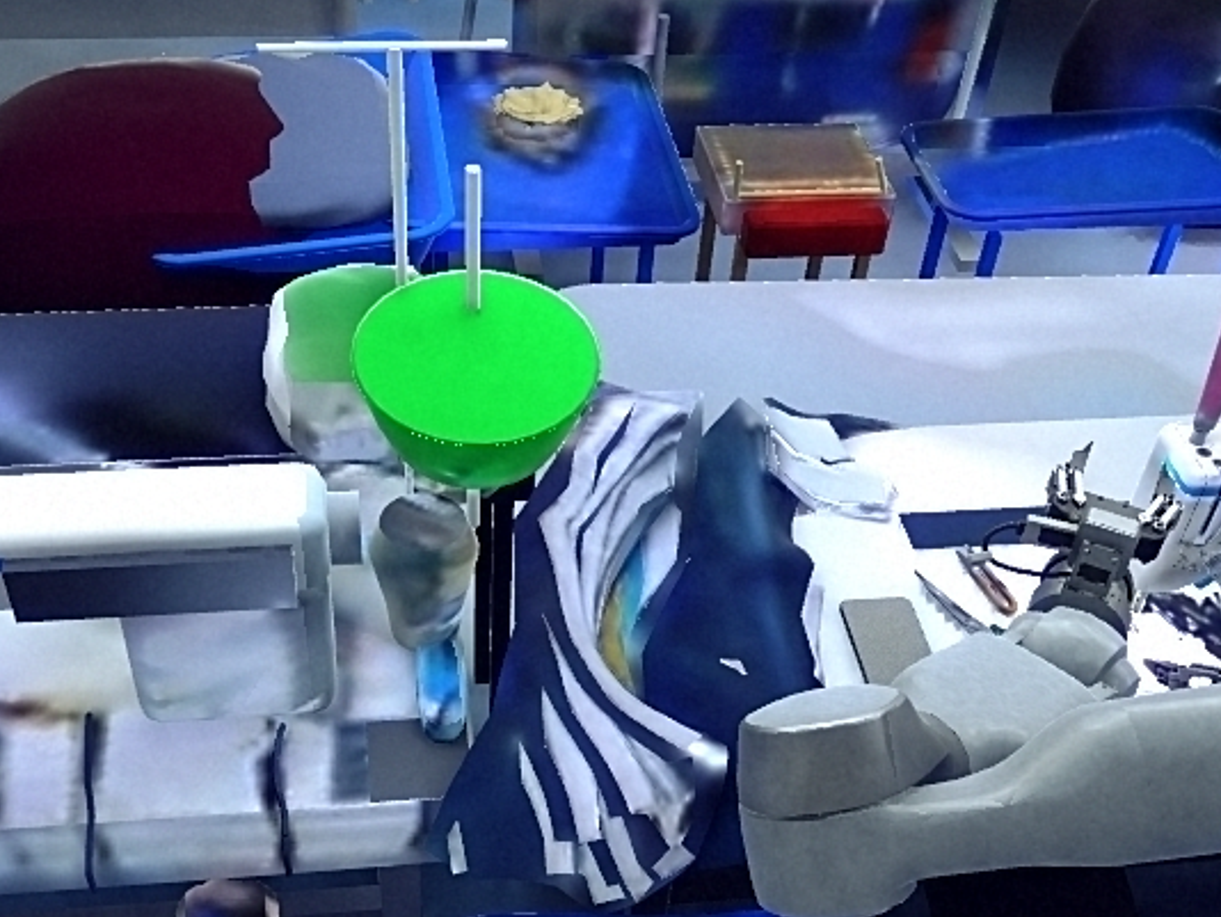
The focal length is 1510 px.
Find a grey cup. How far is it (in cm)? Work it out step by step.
Pixel: (426, 586)
Opposite edges: (407, 494), (450, 638)
Apparent size = sqrt((450 - 407)^2 + (638 - 494)^2) = 150 px
Real size: about 14.8 cm
Distance = focal length * real size / apparent size = 1510 * 14.8 / 150 = 149.0 cm
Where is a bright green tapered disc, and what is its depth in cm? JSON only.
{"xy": [499, 399], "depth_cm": 135.1}
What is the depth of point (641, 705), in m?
1.38
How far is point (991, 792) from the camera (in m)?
0.78
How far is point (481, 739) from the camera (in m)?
1.34
